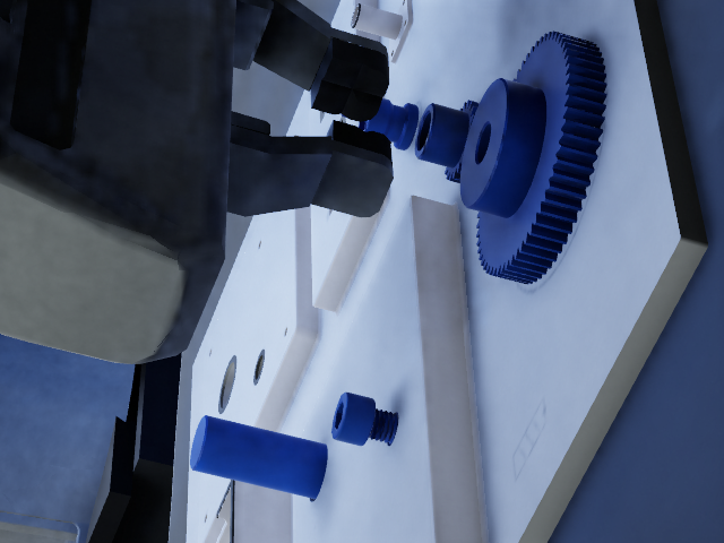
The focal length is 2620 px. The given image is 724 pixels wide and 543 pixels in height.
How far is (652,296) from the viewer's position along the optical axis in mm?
561

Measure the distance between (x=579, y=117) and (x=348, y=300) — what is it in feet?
0.730

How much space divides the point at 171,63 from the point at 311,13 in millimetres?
70

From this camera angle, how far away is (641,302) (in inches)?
22.24

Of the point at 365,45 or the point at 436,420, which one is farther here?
the point at 365,45

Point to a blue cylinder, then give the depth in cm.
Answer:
[265,450], 74.3 cm

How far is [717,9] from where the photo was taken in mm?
585

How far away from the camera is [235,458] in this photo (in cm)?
74.1

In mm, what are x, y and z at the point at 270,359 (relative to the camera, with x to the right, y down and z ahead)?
(-31, 30, 882)

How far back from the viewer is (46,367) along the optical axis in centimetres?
123.6

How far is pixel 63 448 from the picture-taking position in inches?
48.19

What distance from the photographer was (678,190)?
1.855 ft

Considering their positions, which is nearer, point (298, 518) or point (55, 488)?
point (298, 518)

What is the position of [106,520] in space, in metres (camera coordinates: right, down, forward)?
(-0.117, 0.115, 1.204)

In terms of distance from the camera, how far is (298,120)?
98.7 centimetres

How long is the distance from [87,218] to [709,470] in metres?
0.158

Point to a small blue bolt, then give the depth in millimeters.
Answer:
(352, 419), 678 millimeters

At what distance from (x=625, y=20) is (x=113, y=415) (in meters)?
0.641

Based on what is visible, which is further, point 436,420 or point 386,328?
point 386,328

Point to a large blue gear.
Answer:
[545,174]
